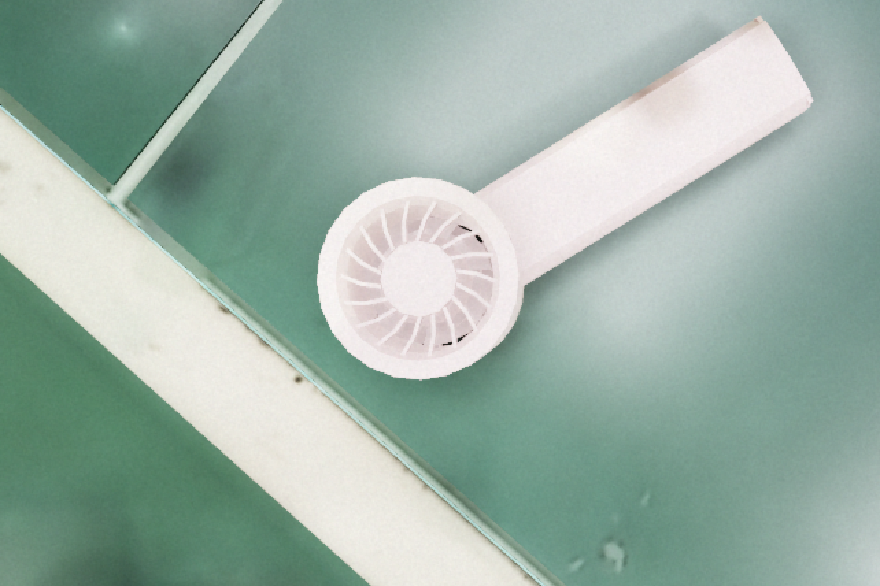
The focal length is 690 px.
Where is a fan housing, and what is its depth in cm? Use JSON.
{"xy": [379, 271], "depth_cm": 20.6}
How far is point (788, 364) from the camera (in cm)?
24.6
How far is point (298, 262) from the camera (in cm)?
25.6
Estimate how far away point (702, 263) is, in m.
0.25
